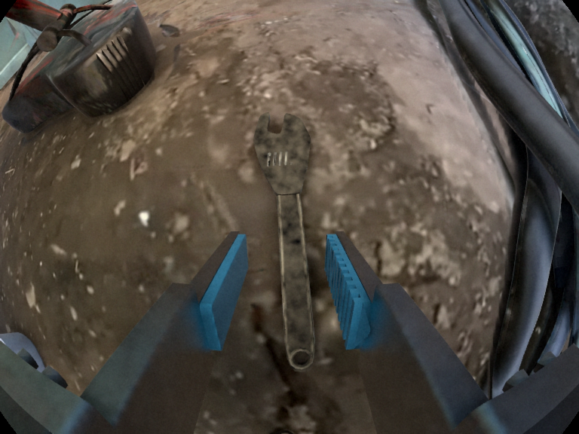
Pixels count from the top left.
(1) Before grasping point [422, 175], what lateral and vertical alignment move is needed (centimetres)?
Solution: Right by 10 centimeters / up by 3 centimeters.
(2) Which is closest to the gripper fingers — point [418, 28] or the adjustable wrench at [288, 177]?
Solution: The adjustable wrench.
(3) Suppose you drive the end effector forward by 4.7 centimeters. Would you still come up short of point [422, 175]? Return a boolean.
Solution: True
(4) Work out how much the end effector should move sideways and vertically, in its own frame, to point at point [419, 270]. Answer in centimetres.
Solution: Right by 8 centimeters / down by 3 centimeters.
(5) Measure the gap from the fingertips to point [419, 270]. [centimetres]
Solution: 10 centimeters.
